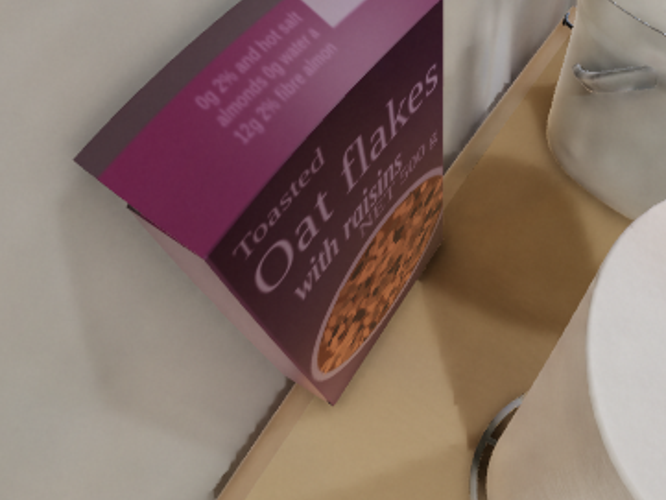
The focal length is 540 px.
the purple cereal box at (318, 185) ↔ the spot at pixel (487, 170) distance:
320 mm
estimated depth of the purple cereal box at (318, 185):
253 mm
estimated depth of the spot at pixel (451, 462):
399 mm
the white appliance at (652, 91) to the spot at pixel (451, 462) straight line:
332 mm
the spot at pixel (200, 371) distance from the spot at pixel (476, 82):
407 mm
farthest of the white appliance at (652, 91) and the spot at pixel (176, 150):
the white appliance at (652, 91)
